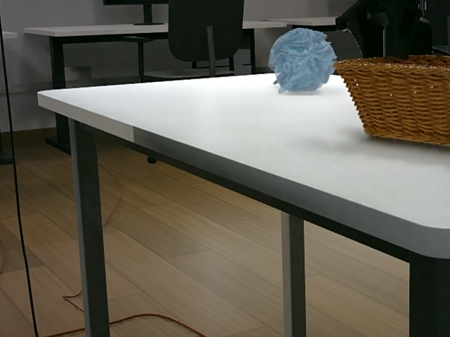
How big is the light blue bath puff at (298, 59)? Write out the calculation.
Physical size ≈ 12.6 cm
Endpoints: (268, 62), (336, 57)
Size in the image = √((336 - 268)² + (62 - 57)²) = 68 px
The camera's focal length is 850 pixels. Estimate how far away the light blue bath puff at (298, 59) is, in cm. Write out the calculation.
Distance = focal length × physical size / size in the image = 850 × 12.6 / 68 = 157.5 cm
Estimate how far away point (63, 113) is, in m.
1.481
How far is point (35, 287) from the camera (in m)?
2.752
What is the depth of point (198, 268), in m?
2.914
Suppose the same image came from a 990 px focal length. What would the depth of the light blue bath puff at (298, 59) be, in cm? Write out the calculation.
Distance = focal length × physical size / size in the image = 990 × 12.6 / 68 = 183.4 cm
